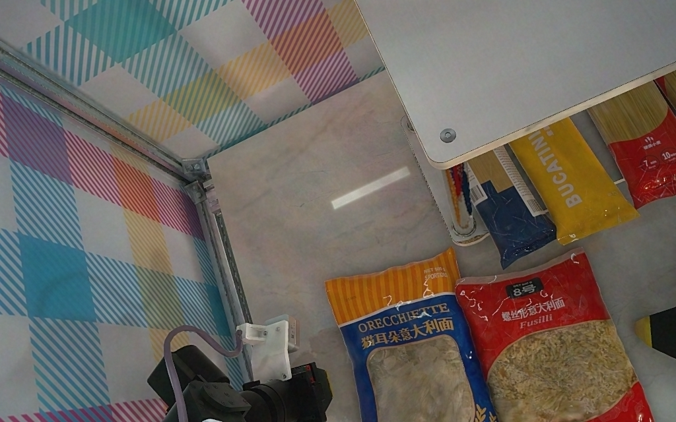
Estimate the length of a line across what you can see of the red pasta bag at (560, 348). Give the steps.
Actual size ≈ 16.4 cm
Endpoints: (483, 375), (616, 329)
Size in the image = √((616 - 483)² + (375 - 329)²) = 141 px
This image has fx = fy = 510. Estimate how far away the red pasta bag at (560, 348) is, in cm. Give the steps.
Depth = focal length · actual size / size in the image = 510 · 16.4 / 141 = 59.3 cm
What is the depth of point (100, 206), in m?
0.645
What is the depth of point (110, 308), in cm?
57.8
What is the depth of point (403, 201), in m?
0.744
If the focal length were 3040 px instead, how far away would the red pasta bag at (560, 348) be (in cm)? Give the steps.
Depth = focal length · actual size / size in the image = 3040 · 16.4 / 141 = 353.6 cm
